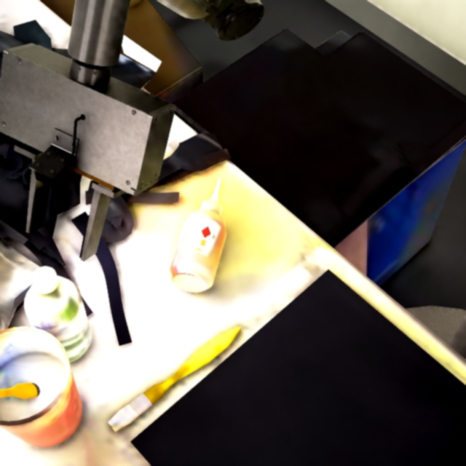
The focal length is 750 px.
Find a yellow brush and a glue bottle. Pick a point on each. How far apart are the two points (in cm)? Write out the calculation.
Yellow brush: pixel (196, 359), depth: about 97.3 cm
Glue bottle: pixel (204, 239), depth: about 101.7 cm
Difference in the image plane: about 15.5 cm
Depth difference = 101.7 - 97.3 = 4.4 cm
Distance = sqrt(difference in the image plane^2 + depth difference^2) = sqrt(15.5^2 + 4.4^2) = 16.1 cm
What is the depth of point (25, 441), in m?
0.892
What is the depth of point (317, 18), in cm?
255.4
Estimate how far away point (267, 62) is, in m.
1.694
